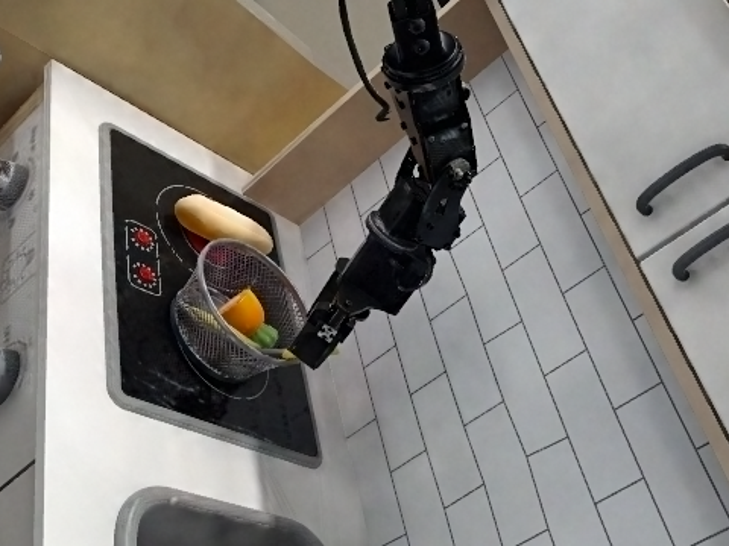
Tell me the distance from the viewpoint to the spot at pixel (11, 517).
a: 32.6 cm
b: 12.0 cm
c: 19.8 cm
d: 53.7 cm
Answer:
d
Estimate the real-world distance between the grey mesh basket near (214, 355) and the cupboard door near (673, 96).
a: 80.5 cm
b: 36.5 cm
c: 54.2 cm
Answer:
b
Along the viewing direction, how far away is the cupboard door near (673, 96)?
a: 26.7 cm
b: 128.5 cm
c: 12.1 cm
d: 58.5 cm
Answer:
d
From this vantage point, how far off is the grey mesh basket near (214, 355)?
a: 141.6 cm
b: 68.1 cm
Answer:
b
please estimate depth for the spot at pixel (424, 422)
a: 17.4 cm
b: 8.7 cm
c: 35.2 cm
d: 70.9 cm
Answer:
d
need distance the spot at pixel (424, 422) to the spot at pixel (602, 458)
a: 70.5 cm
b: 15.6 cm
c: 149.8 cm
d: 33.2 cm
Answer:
b
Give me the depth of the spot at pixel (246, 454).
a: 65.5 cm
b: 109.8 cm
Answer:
a
